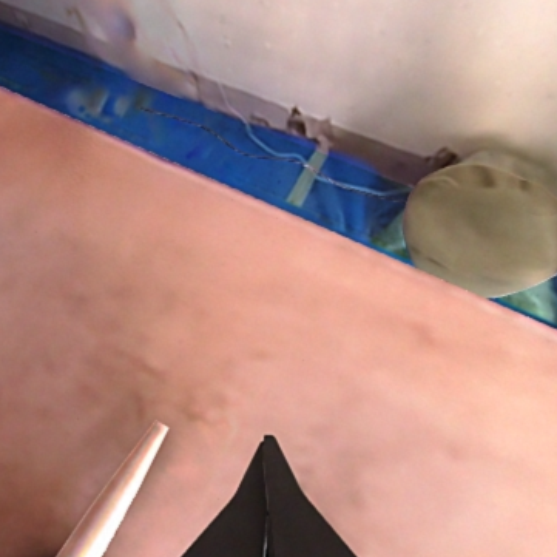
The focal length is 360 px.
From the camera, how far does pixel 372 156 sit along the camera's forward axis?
1.07 meters

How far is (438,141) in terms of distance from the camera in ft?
3.14

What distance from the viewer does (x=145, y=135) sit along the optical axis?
1132 mm

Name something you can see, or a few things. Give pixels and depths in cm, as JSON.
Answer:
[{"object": "round olive container", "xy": [502, 229], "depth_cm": 80.2}]

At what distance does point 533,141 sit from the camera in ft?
2.86

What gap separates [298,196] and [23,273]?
3.027 ft

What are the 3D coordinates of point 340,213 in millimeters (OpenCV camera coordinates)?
(144, -134, 1060)

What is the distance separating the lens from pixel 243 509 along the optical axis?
65 mm

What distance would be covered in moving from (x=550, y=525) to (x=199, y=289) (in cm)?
19.4

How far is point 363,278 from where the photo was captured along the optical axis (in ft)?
0.65

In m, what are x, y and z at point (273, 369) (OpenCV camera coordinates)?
(-0.005, 0.051, 0.176)

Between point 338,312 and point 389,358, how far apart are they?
0.110 ft

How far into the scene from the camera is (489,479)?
16.2 cm

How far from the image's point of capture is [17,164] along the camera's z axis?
0.22 meters
